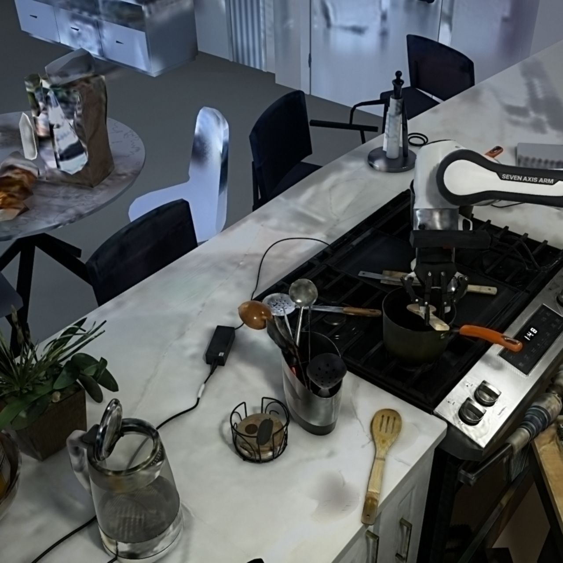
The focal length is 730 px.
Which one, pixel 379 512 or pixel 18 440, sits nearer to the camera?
pixel 379 512

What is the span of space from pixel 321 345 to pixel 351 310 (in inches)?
9.40

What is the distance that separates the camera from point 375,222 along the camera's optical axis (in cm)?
219.3

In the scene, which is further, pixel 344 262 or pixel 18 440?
pixel 344 262

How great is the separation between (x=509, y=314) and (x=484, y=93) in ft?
4.789

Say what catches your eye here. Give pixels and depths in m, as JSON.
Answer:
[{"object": "wire basket", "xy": [279, 430], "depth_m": 1.476}, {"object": "silver ladle", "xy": [302, 298], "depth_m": 1.645}, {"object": "green plant", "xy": [27, 400], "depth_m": 1.415}, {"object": "black slotted spoon", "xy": [312, 366], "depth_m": 1.305}, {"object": "electric kettle", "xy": [123, 476], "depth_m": 1.208}]

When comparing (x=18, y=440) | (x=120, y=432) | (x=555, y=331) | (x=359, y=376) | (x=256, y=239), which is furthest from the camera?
(x=256, y=239)

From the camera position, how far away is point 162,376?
1.728 metres

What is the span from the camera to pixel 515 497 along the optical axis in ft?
7.624

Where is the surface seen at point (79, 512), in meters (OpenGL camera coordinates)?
(-0.395, -0.453, -1.432)

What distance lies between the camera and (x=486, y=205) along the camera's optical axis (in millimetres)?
1374

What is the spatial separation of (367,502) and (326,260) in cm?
78.9

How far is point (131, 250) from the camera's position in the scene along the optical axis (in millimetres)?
2208

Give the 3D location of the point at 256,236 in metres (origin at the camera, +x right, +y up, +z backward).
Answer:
(-0.075, 0.134, -2.193)

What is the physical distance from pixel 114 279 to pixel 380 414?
95.2cm

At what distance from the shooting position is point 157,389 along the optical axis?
169.4 centimetres

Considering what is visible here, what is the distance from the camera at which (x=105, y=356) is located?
1787mm

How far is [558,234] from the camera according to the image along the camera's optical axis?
7.107 feet
